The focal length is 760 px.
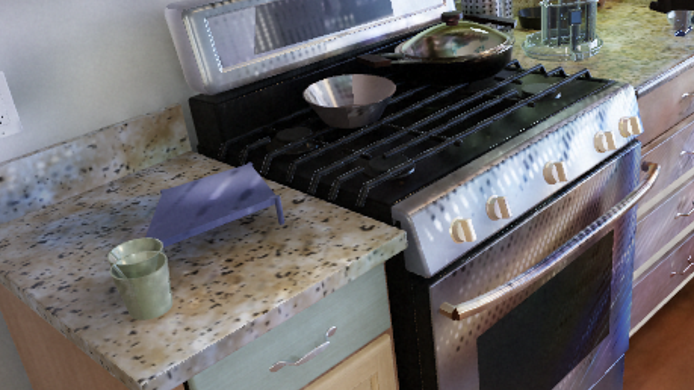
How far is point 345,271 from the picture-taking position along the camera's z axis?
1128 millimetres

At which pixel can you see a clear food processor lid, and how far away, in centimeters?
(545, 41), 189.9 centimeters

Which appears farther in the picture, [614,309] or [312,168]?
[614,309]

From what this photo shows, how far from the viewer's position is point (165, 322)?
3.442 feet

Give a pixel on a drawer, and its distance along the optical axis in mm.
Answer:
(659,221), 1992 mm

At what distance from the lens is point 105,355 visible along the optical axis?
3.272ft

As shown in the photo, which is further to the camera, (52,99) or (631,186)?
(631,186)

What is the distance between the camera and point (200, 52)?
148.8 centimetres

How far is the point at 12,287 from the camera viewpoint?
1.219 m

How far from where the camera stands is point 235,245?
1228mm

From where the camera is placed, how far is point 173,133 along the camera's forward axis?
5.269 feet

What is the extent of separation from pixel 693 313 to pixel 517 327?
45.14 inches

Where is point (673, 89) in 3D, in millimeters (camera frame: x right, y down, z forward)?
(818, -264, 1857)

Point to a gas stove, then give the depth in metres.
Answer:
[443,144], 1.380 metres

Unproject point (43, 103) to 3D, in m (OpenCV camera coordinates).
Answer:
(-0.562, -0.168, 1.459)

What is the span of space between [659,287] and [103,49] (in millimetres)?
1586

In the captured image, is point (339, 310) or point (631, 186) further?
point (631, 186)

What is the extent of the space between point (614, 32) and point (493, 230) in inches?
40.87

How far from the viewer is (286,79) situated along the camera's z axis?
1630 mm

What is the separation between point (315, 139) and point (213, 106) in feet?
0.683

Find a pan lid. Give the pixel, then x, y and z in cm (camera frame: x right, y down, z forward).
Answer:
(469, 35), at (27.3, -35.4, 168.5)
